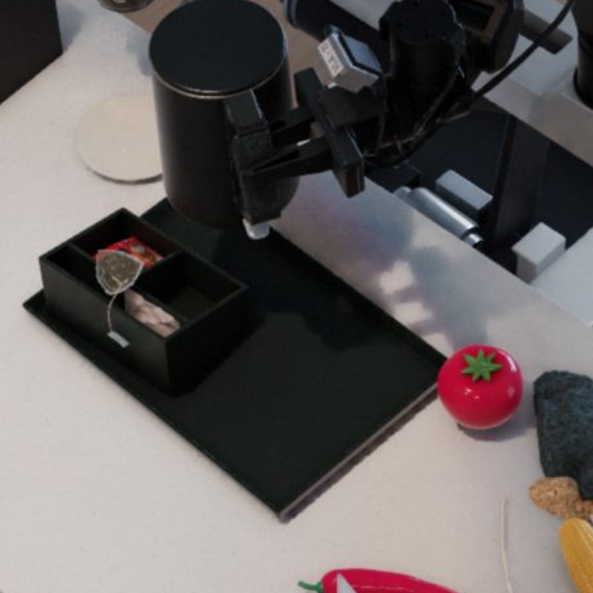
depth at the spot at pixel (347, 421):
8.2ft
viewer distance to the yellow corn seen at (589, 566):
7.7ft
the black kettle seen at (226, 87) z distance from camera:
7.6ft
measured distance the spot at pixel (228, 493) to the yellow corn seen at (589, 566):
1.1ft
